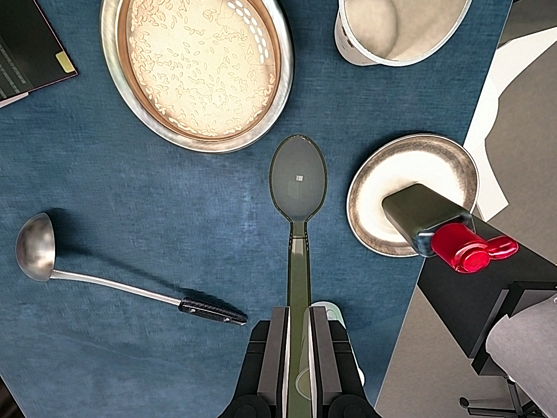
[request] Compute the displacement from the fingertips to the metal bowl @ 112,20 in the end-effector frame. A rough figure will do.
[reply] Travel 5 in to the left, 6 in up and 4 in forward.
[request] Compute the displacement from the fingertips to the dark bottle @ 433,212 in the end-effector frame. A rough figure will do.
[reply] Travel 4 in to the right, 1 in up and 4 in forward.
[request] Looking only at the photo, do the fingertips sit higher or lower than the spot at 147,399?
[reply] In the photo, the fingertips appear higher than the spot at 147,399.
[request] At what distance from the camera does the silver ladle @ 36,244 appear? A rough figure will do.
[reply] About 8 in.
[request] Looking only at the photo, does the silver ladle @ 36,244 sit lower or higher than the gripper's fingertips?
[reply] In the photo, the silver ladle @ 36,244 appears higher than the gripper's fingertips.
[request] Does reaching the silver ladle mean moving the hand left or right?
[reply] The silver ladle? left.
